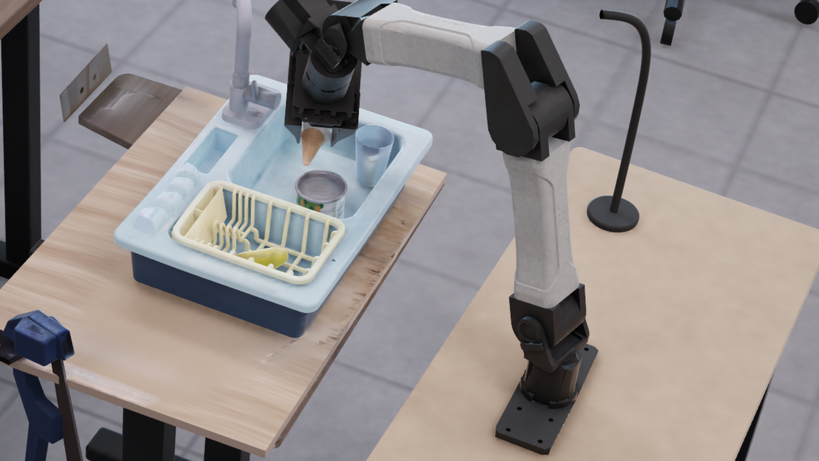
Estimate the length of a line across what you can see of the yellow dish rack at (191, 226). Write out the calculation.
Physical span ≈ 18.6 cm
Edge pixels: (187, 207), (328, 255)
Span in pixels = √((328 − 187)² + (255 − 207)²) = 149 px
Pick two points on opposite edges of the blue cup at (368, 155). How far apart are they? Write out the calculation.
Physical span ≈ 4.4 cm
Edge pixels: (355, 155), (389, 155)
Span in pixels = 389 − 355 = 34 px
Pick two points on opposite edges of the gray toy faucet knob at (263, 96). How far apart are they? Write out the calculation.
Physical span ≈ 4.5 cm
Edge pixels: (248, 89), (279, 104)
Span in pixels = √((279 − 248)² + (104 − 89)²) = 34 px
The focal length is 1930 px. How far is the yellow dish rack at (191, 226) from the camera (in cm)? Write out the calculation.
Distance from the camera = focal length × physical span / span in pixels = 1930 × 18.6 / 149 = 240.9 cm
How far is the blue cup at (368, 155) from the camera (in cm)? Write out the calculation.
Distance from the camera = focal length × physical span / span in pixels = 1930 × 4.4 / 34 = 249.8 cm
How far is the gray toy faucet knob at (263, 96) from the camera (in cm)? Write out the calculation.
Distance from the camera = focal length × physical span / span in pixels = 1930 × 4.5 / 34 = 255.4 cm
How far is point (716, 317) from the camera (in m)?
2.486
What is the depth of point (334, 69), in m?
2.285
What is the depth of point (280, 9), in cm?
229.6
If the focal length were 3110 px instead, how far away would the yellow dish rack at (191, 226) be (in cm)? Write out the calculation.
Distance from the camera = focal length × physical span / span in pixels = 3110 × 18.6 / 149 = 388.2 cm
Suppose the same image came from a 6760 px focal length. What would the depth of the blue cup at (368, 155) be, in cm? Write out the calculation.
Distance from the camera = focal length × physical span / span in pixels = 6760 × 4.4 / 34 = 874.8 cm
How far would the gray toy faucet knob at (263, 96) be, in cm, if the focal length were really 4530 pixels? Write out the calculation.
Distance from the camera = focal length × physical span / span in pixels = 4530 × 4.5 / 34 = 599.6 cm
